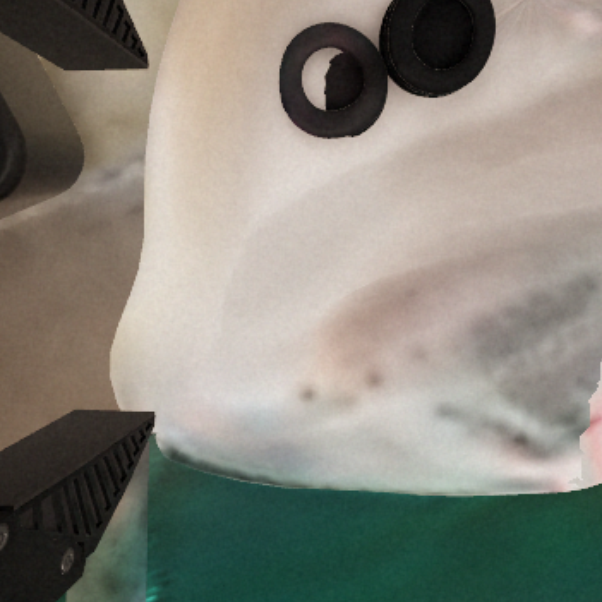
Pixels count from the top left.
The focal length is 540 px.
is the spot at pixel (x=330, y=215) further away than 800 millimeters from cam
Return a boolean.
False

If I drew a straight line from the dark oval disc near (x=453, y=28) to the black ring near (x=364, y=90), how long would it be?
92 millimeters.

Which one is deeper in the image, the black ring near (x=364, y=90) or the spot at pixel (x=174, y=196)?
The black ring near (x=364, y=90).

